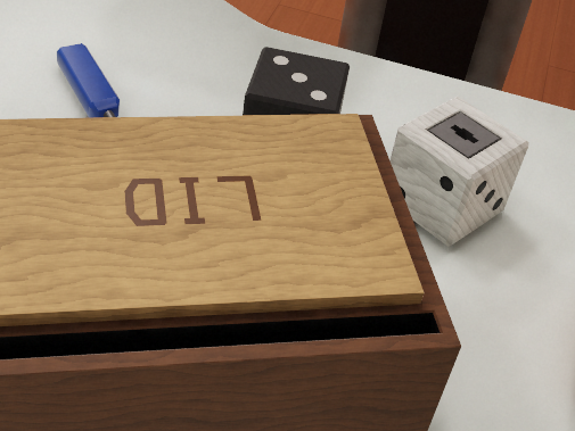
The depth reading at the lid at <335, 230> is 33.1 cm.
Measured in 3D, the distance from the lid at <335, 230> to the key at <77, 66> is 24.5 cm.
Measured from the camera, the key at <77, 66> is 51.4 cm away.
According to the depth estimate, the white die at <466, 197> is 43.8 cm from the camera.
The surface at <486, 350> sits 41.8 cm from the camera.
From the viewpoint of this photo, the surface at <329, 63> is 48.4 cm away.
